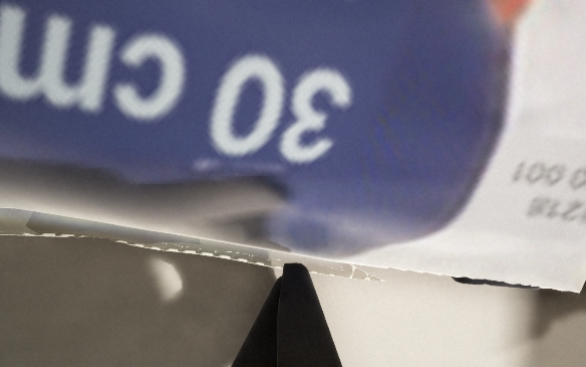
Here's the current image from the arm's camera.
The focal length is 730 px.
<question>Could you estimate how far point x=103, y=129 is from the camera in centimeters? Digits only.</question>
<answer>8.6</answer>
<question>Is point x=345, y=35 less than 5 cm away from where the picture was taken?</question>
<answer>nope</answer>
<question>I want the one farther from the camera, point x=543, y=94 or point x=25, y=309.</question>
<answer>point x=25, y=309</answer>
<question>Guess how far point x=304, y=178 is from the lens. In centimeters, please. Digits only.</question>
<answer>9.3</answer>
